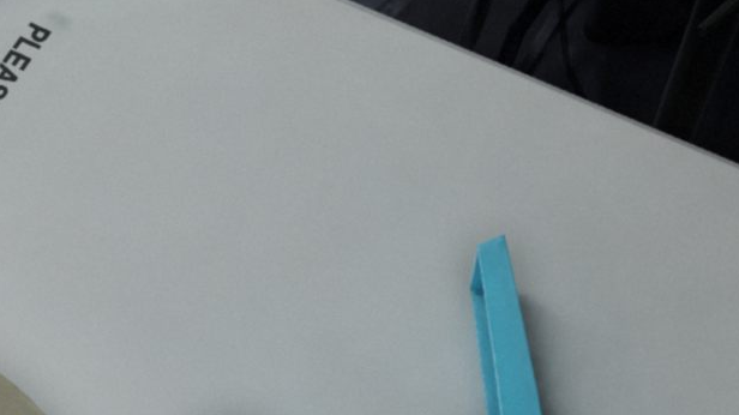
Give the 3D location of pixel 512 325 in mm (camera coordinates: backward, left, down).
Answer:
(-300, -30, 25)

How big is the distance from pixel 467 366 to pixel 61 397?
91 millimetres

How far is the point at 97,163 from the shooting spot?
340 mm

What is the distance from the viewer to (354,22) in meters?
0.360

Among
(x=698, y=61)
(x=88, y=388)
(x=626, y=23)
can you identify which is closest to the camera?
(x=88, y=388)

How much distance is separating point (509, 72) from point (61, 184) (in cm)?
11.3

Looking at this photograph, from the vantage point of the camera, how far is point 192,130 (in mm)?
345

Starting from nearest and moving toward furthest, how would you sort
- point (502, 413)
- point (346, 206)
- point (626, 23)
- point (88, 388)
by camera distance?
1. point (502, 413)
2. point (88, 388)
3. point (346, 206)
4. point (626, 23)

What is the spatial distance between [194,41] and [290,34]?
24mm

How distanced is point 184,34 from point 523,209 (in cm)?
9.7

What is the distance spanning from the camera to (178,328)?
32.2 cm

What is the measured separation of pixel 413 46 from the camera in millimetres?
357

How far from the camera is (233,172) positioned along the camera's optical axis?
34.0cm

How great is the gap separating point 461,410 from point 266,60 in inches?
4.02

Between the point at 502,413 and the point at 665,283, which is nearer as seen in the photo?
the point at 502,413

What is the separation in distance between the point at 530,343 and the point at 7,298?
0.120 meters

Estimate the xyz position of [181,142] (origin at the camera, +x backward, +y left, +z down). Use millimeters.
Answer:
(-343, 46, -16)

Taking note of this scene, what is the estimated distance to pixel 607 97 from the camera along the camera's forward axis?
3.821 ft

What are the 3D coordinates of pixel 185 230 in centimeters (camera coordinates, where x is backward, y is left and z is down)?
(-33.3, 4.3, 0.6)

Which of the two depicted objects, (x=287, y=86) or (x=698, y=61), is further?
(x=698, y=61)

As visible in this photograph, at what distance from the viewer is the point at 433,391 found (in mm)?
316

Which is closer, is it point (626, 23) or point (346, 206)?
point (346, 206)

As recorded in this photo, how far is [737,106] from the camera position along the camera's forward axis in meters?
1.168
